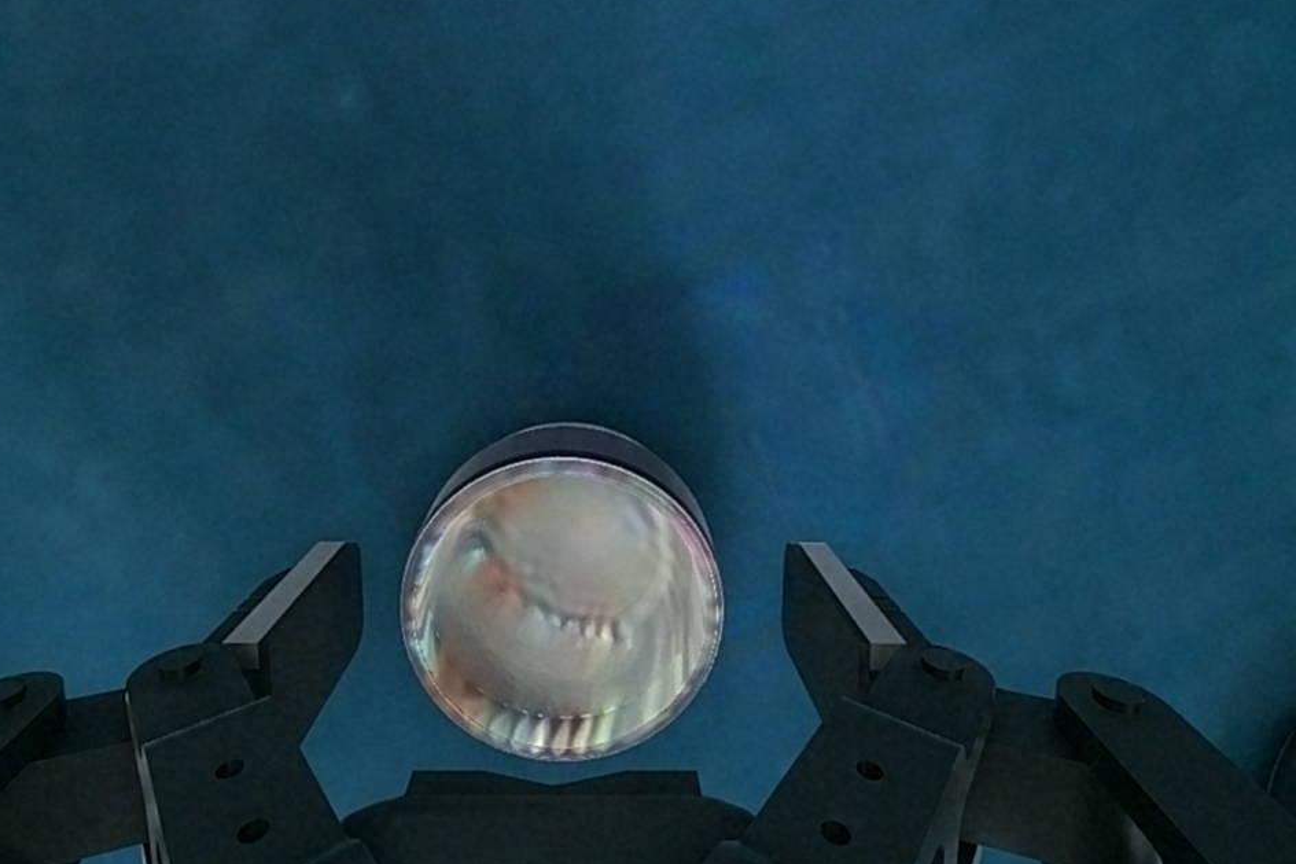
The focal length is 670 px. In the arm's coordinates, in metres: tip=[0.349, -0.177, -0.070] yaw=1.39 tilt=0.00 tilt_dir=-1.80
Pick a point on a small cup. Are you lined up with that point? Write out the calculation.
Small cup: pixel (538, 650)
Where the gripper would land: (575, 537)
Gap right in the image ≈ -0.008 m
Gap up in the image ≈ -0.025 m
Image right, in the arm's axes = (cos(yaw), sin(yaw)) = (cos(1.39), sin(1.39)) = (0.180, 0.984)
Image up, in the arm's axes = (-sin(yaw), cos(yaw)) = (-0.984, 0.180)
Move = gap right × image right + gap up × image up = -0.008 × (0.180, 0.984) + (-0.025) × (-0.984, 0.180) = (0.023, -0.012) m
Target = tip + move = (0.349, -0.177) + (0.023, -0.012) = (0.372, -0.189) m
Distance to move = √(0.023² + (-0.012)²) = 0.026 m
Lined up (within 0.02 m)? 0.026 ≥ 0.02, so no
